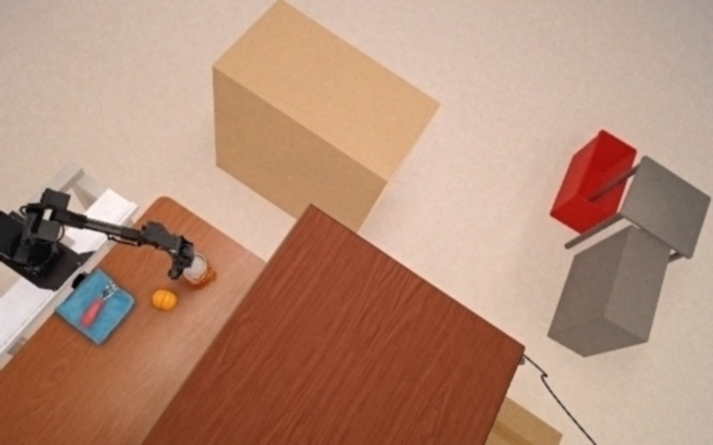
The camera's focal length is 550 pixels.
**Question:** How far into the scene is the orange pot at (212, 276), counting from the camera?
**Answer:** 1.54 m

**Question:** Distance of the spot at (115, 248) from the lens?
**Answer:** 1.51 m

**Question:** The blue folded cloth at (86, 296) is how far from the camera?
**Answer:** 1.44 m

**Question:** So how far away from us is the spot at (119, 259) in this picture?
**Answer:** 1.50 m

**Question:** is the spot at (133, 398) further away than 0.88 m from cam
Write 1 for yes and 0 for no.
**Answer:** 1

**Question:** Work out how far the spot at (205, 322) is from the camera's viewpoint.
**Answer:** 1.49 m

